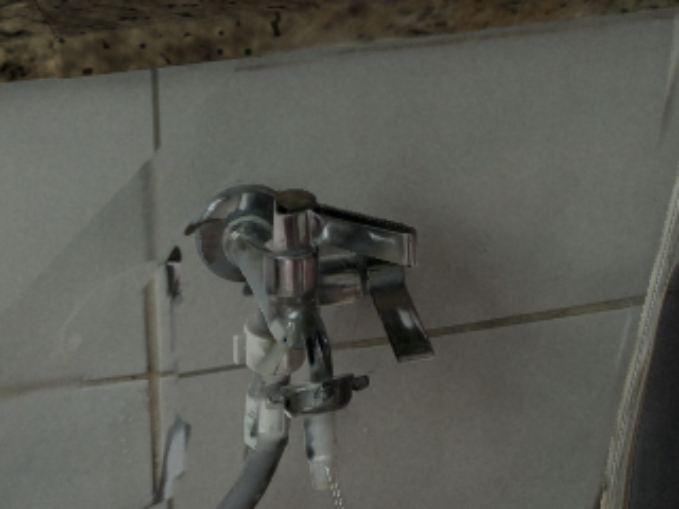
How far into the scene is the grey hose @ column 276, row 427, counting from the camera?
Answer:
Approx. 36.7 inches.
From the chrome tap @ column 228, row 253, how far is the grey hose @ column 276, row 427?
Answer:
Approx. 3.3 inches.
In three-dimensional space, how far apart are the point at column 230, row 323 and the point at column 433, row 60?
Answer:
Approx. 6.2 inches.
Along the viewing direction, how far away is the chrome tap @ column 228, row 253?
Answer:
Approx. 36.6 inches.
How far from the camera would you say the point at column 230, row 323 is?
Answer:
Approx. 37.8 inches.
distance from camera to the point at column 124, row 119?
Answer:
Approx. 35.3 inches.
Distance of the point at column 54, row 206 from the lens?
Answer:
Approx. 35.6 inches.
